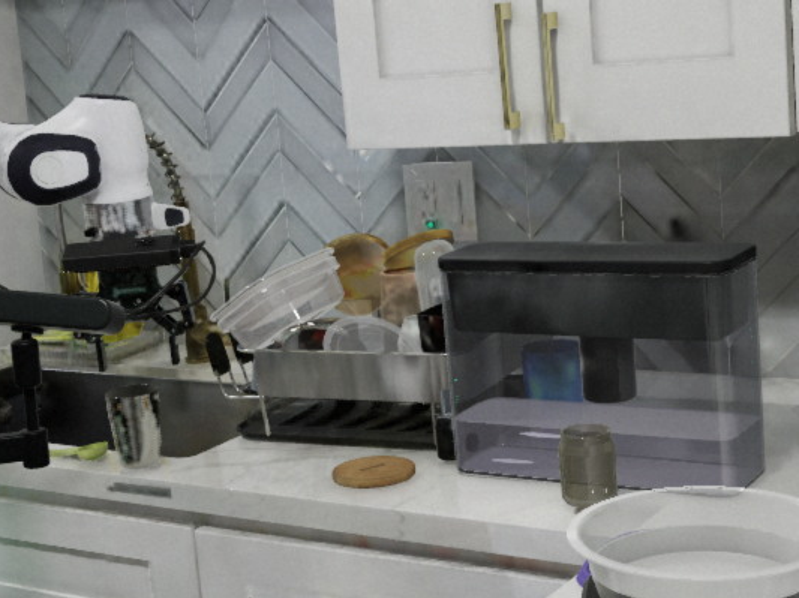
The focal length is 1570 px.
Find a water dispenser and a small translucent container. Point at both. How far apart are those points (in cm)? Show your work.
Water dispenser: at (697, 252), depth: about 167.7 cm
Small translucent container: at (592, 469), depth: about 167.0 cm
Difference in the image plane: about 25.8 cm
Depth difference = 167.7 - 167.0 = 0.7 cm
Total distance = sqrt(difference in the image plane^2 + depth difference^2) = sqrt(25.8^2 + 0.7^2) = 25.8 cm
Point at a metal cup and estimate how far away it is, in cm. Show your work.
Position in the image: (138, 435)
Edges: (130, 385), (141, 469)
Apparent size = sqrt((141 - 130)^2 + (469 - 385)^2) = 85 px
Physical size: about 11.4 cm
Distance from the camera = focal length * physical size / apparent size = 1570 * 11.4 / 85 = 210.6 cm
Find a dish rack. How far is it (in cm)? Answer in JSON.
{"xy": [348, 384], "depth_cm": 197.1}
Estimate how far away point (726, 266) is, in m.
1.620
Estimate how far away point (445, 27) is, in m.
1.930
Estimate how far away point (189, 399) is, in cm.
254.7
